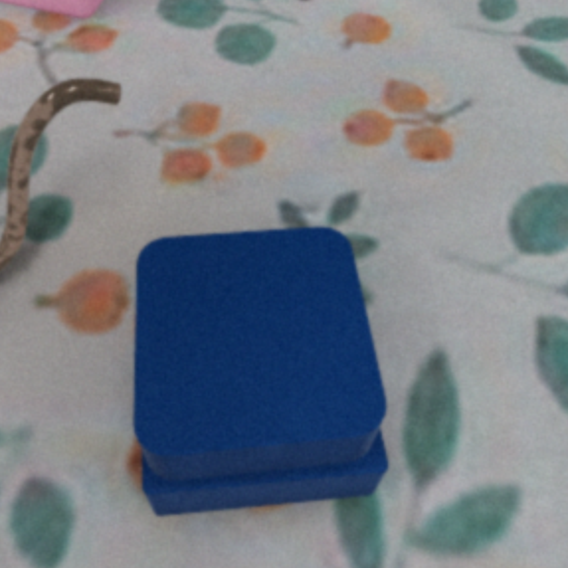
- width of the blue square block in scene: 6.2 cm.
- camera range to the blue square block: 16.8 cm.
